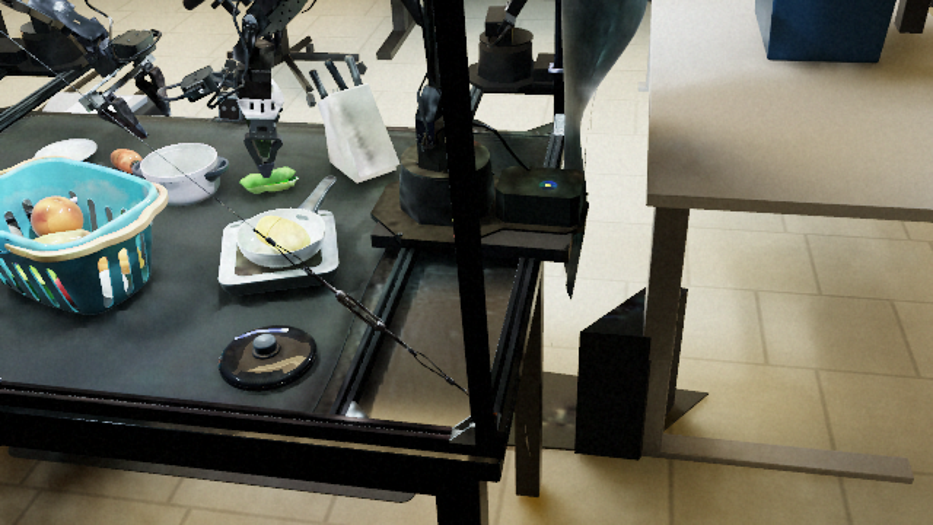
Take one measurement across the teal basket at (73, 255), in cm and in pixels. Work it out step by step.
Physical size ≈ 19.9 cm
Edges: (56, 307), (89, 163)
Apparent size = √((89 - 56)² + (307 - 163)²) = 148 px
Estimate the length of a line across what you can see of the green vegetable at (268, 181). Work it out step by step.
Physical size ≈ 7.6 cm
Edges: (245, 186), (293, 176)
Apparent size = √((293 - 245)² + (186 - 176)²) = 49 px
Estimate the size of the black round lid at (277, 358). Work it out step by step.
Physical size ≈ 11.4 cm
Edges: (218, 358), (316, 358)
Apparent size = 316 - 218 = 98 px
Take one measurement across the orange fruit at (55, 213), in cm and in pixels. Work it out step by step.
Physical size ≈ 4.9 cm
Edges: (52, 196), (59, 231)
Apparent size = √((59 - 52)² + (231 - 196)²) = 36 px
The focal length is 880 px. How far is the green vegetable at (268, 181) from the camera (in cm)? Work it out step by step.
Distance from the camera = focal length × physical size / apparent size = 880 × 7.6 / 49 = 136.5 cm
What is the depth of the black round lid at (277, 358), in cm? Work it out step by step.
Distance from the camera = focal length × physical size / apparent size = 880 × 11.4 / 98 = 102.4 cm
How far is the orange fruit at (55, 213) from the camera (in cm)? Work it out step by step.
Distance from the camera = focal length × physical size / apparent size = 880 × 4.9 / 36 = 119.8 cm
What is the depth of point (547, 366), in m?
2.167
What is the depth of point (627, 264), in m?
2.523
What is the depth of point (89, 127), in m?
1.615
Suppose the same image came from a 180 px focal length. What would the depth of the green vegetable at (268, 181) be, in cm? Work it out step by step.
Distance from the camera = focal length × physical size / apparent size = 180 × 7.6 / 49 = 27.9 cm
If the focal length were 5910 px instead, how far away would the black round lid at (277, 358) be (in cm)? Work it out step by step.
Distance from the camera = focal length × physical size / apparent size = 5910 × 11.4 / 98 = 687.5 cm
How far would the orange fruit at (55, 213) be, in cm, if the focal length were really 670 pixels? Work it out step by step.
Distance from the camera = focal length × physical size / apparent size = 670 × 4.9 / 36 = 91.2 cm
